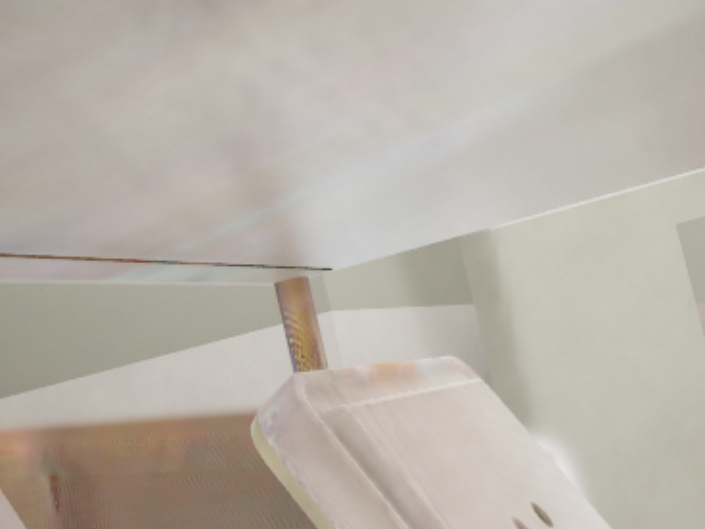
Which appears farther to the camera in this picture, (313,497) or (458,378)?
(458,378)

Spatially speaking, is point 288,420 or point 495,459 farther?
point 495,459

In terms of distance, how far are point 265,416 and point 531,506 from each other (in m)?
0.214

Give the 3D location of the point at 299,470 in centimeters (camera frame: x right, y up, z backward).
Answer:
(-2.4, -9.4, -56.5)

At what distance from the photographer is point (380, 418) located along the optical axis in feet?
2.032

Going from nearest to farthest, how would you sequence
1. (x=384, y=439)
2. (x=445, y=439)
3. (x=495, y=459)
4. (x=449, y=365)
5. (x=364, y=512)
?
(x=364, y=512) < (x=384, y=439) < (x=445, y=439) < (x=495, y=459) < (x=449, y=365)

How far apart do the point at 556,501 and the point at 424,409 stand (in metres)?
0.138

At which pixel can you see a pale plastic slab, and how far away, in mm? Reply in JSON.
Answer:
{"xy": [466, 526], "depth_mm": 599}

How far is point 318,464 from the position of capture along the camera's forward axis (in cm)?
56.2

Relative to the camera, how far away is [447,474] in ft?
2.092

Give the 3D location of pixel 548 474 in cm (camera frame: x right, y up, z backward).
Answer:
(13.0, -13.9, -81.5)

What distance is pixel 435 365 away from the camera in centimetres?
82.7

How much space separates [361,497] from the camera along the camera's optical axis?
555 mm

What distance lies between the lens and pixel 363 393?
2.180ft

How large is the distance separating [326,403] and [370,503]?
0.069 metres

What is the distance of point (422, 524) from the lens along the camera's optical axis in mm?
570

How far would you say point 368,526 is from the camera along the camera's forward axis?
21.77 inches

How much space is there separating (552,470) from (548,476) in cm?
2.2
